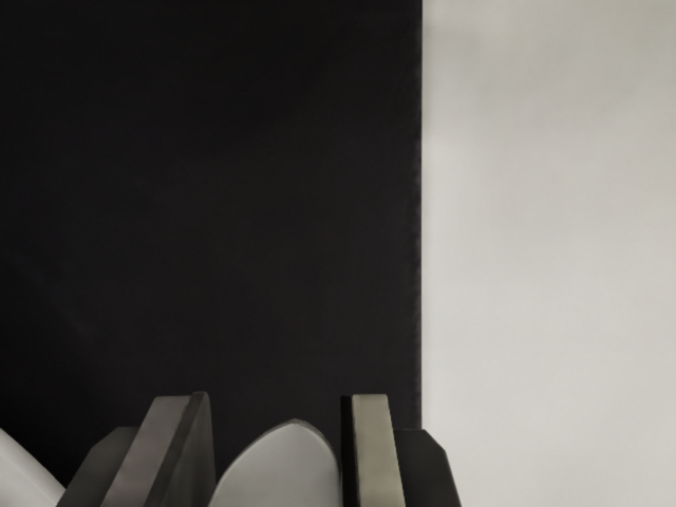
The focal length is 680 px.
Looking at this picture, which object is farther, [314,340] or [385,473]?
[314,340]

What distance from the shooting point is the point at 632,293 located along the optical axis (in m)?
0.143

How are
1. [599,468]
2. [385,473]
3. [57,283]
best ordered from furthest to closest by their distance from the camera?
[599,468] → [57,283] → [385,473]

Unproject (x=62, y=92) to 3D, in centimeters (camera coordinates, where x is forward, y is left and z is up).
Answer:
(12.3, 5.0, 2.9)

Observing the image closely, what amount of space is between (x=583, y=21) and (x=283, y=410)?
0.327 ft

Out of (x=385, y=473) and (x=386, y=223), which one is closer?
(x=385, y=473)

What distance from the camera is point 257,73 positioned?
0.122 metres

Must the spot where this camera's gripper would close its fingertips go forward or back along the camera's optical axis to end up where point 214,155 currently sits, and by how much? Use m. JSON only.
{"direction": "forward", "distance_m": 0.032}

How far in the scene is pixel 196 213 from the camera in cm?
13.3

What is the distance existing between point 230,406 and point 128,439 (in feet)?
0.216

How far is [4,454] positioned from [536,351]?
107 mm

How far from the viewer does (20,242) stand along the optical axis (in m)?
0.135

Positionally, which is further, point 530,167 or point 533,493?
point 533,493

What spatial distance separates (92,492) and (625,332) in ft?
0.374

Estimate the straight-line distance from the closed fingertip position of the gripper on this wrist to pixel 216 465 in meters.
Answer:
0.069

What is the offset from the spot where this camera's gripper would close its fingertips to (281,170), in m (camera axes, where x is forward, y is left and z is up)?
(0.033, 0.002, 0.044)

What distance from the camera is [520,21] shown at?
120mm

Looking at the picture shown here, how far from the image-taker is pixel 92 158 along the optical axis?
0.128m

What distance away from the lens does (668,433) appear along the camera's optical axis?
0.517ft

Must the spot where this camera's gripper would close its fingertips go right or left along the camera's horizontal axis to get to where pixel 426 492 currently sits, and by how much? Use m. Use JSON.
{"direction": "right", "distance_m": 0.019}

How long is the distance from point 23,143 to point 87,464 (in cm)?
7.0

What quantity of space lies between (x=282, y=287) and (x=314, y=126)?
0.034 metres

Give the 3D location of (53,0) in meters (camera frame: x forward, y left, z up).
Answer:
(0.117, 0.049, 0.044)

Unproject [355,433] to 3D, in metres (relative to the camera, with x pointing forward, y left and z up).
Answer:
(0.082, -0.002, -0.022)

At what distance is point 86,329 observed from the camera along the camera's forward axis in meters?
0.144

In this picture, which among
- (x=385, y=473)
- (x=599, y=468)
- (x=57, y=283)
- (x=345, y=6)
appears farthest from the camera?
(x=599, y=468)

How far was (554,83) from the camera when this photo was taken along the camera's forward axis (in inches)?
4.91
